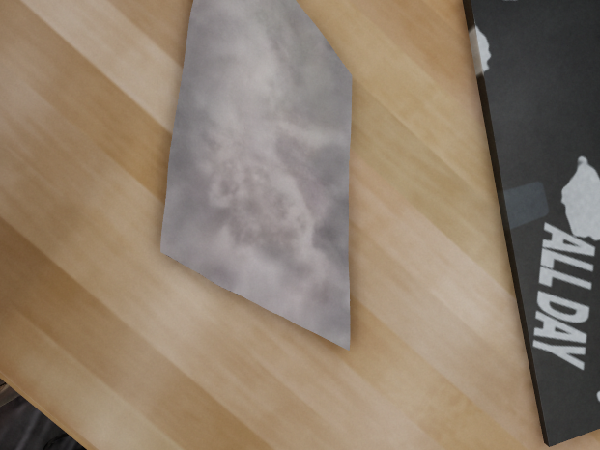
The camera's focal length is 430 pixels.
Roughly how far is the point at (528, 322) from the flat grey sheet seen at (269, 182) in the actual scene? 14.1 cm
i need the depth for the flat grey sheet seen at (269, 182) 19.4 cm
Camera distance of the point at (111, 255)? 19.9 cm
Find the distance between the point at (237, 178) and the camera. 19.1 cm
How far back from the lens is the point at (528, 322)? 20.8 cm
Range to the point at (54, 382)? 19.9 cm
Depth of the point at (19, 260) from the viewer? 19.6 cm
